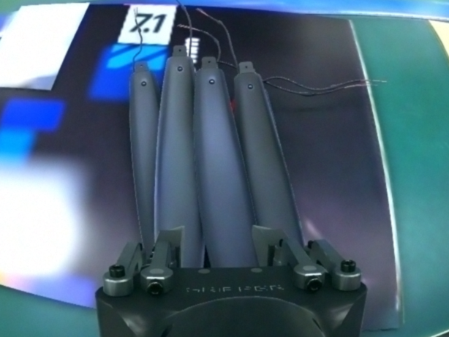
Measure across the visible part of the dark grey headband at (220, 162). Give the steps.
True size ≈ 4.1 cm
Opposite edges: (195, 166), (243, 160)
Apparent size = √((243 - 195)² + (166 - 160)²) = 48 px
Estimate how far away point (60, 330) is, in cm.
25.5
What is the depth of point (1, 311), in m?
0.259
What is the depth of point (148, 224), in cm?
28.6
